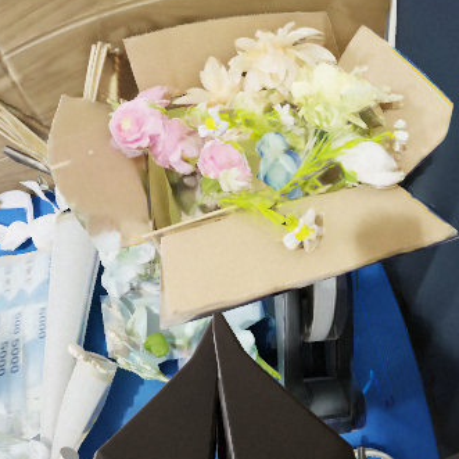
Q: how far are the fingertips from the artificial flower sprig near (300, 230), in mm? 83mm
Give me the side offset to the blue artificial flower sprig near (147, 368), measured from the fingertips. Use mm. left: 58mm
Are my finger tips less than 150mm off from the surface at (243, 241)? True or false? true
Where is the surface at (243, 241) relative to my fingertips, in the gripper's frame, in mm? right: 19mm; down: 11mm; forward: 94mm
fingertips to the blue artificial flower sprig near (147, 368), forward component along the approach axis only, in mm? 84mm
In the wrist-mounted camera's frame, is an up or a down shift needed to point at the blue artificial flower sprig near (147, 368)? down
